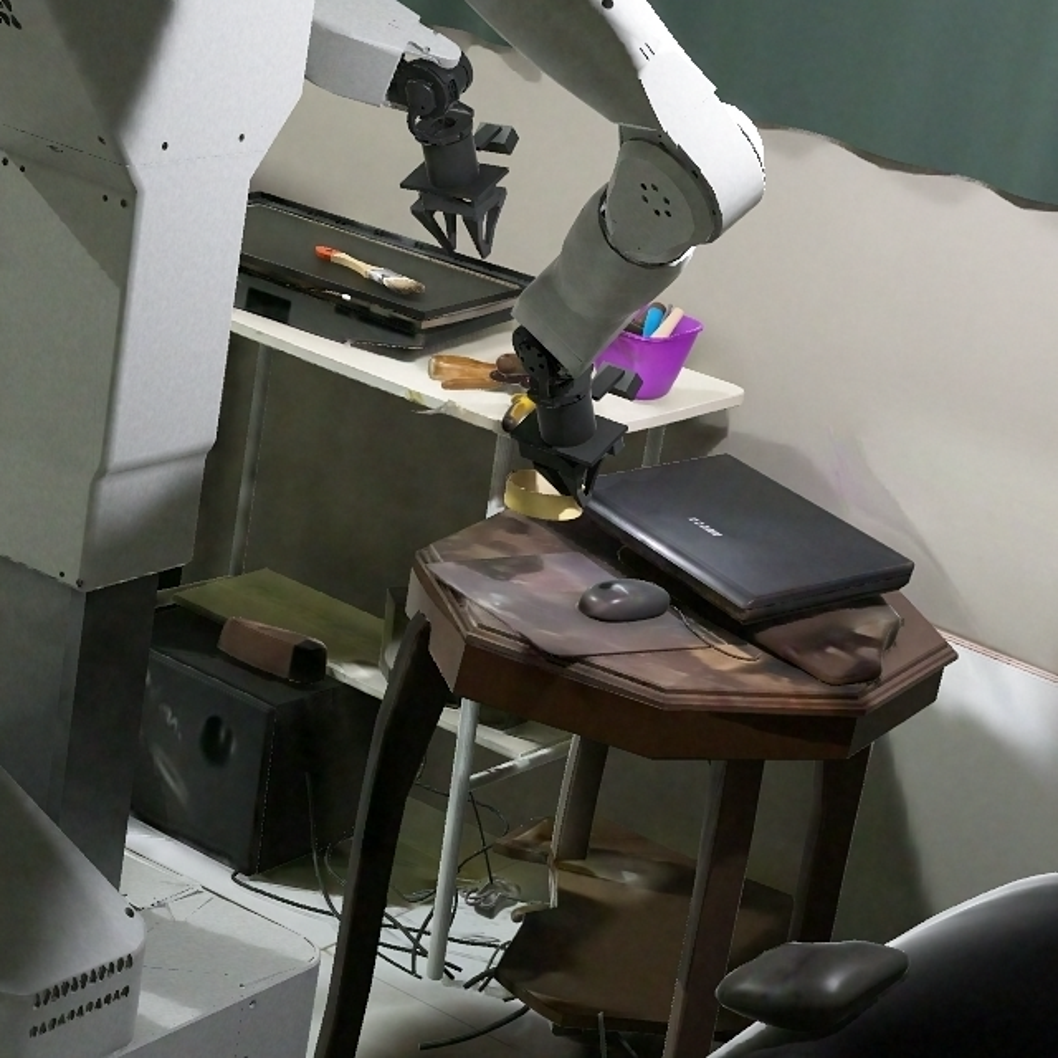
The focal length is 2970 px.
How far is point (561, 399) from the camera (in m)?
2.938
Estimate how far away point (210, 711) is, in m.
3.695
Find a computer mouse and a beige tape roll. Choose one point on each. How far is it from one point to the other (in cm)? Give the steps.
Computer mouse: at (632, 597), depth ≈ 302.2 cm
Beige tape roll: at (534, 493), depth ≈ 304.1 cm
Difference across the image ≈ 14.5 cm
Depth difference = 304.1 - 302.2 = 1.9 cm
Total distance = √(difference across the image² + depth difference²) = √(14.5² + 1.9²) = 14.6 cm
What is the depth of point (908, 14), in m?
3.336
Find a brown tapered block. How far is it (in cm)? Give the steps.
Position in the image: (270, 653)
Opposite edges: (221, 632), (327, 667)
Apparent size = √((327 - 221)² + (667 - 632)²) = 112 px
Real size ≈ 14.4 cm
Depth = focal length · real size / apparent size = 2970 · 14.4 / 112 = 381.9 cm
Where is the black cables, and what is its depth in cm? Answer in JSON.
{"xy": [501, 898], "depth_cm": 372.6}
